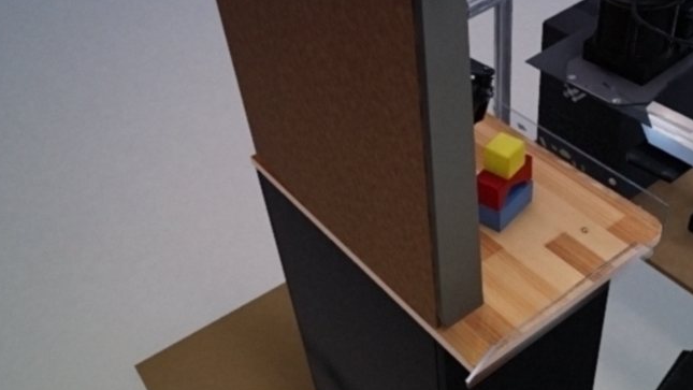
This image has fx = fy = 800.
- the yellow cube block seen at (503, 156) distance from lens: 0.751 metres.
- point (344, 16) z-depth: 0.581 metres.
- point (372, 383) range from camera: 0.980 metres.
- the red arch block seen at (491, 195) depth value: 0.770 metres.
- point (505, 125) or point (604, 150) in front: Point (505, 125).
